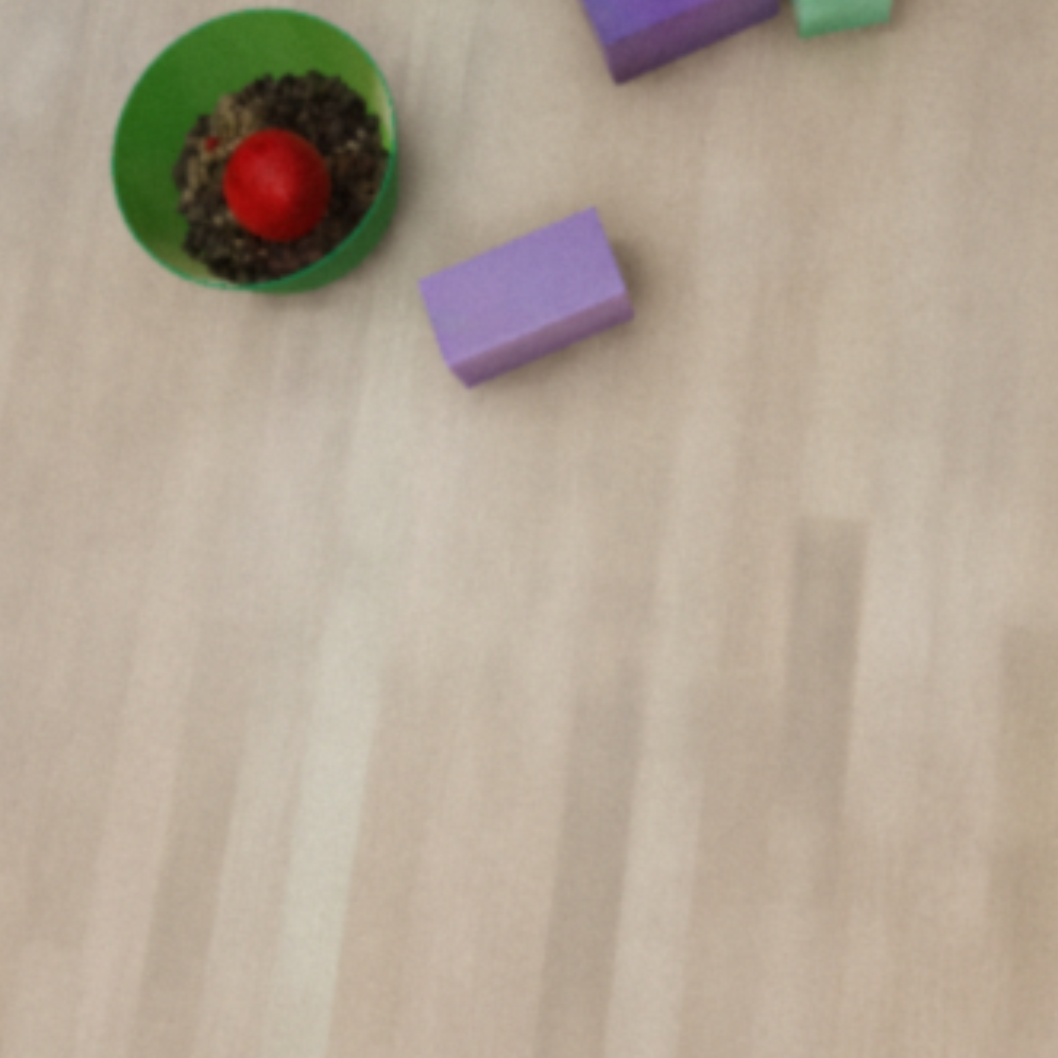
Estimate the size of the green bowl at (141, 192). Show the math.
Real size ≈ 11.7 cm
Opposite edges: (112, 151), (398, 151)
Size in the image = 398 − 112 = 286 px
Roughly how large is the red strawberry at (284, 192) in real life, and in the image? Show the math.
Real size ≈ 4.4 cm
Opposite edges: (239, 146), (318, 226)
Size in the image = √((318 − 239)² + (226 − 146)²) = 112 px
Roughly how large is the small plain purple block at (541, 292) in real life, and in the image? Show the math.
Real size ≈ 7.5 cm
Opposite edges: (436, 337), (614, 262)
Size in the image = √((614 − 436)² + (337 − 262)²) = 193 px
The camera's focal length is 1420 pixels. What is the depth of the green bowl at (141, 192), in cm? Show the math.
Distance from the camera = focal length × real size / size in the image = 1420 × 11.7 / 286 = 58.1 cm
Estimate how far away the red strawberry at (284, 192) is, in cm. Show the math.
Distance from the camera = focal length × real size / size in the image = 1420 × 4.4 / 112 = 55.8 cm
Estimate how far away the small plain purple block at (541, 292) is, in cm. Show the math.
Distance from the camera = focal length × real size / size in the image = 1420 × 7.5 / 193 = 55.2 cm
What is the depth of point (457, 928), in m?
0.546
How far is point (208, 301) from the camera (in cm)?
61.2
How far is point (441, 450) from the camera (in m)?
0.583
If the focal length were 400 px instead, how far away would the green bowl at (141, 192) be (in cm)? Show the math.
Distance from the camera = focal length × real size / size in the image = 400 × 11.7 / 286 = 16.4 cm
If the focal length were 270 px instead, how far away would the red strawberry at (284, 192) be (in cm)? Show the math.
Distance from the camera = focal length × real size / size in the image = 270 × 4.4 / 112 = 10.6 cm
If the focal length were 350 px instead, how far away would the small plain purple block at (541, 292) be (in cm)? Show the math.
Distance from the camera = focal length × real size / size in the image = 350 × 7.5 / 193 = 13.6 cm
